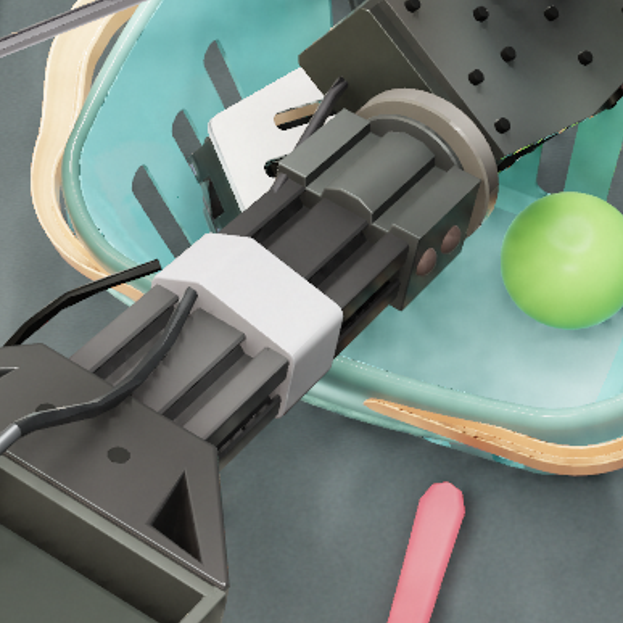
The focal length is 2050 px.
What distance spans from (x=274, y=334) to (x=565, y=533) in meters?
0.330

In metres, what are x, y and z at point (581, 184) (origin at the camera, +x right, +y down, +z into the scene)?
(0.111, -0.052, 0.837)

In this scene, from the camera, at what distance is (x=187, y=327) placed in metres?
0.493

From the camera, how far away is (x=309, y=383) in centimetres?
50.9

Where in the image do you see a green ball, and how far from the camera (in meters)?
(554,279), 0.794 meters

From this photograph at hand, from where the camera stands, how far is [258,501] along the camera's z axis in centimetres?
81.0

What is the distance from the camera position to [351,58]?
0.566 m

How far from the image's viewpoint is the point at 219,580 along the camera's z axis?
43.2 cm

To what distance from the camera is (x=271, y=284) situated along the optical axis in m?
0.502

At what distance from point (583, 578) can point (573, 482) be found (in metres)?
0.040

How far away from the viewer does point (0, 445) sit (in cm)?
42.0

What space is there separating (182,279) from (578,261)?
32.4 centimetres

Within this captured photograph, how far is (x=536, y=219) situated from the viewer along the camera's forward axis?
80.4 cm

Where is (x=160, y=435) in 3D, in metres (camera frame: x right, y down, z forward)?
(-0.034, 0.028, 0.460)

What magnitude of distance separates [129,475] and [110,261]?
0.277 m
